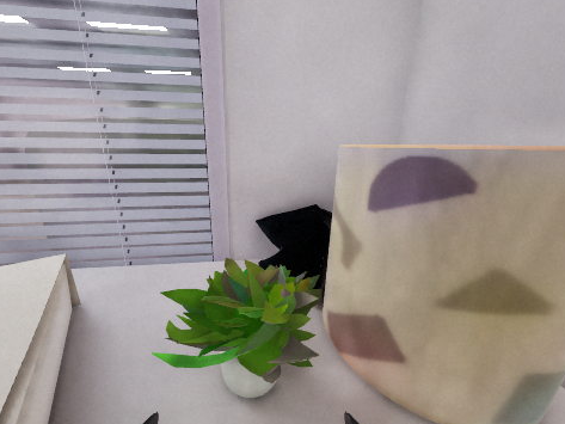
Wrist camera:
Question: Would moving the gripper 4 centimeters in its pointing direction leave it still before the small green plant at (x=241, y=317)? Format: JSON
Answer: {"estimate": false}

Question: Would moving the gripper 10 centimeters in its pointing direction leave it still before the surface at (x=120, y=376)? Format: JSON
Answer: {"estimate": false}

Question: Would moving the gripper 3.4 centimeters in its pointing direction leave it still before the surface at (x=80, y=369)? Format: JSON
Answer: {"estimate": true}

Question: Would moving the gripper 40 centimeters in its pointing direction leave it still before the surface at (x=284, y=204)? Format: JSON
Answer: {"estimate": false}

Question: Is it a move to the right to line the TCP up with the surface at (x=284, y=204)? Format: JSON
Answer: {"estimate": true}

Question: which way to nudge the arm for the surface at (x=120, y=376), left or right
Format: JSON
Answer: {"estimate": "left"}

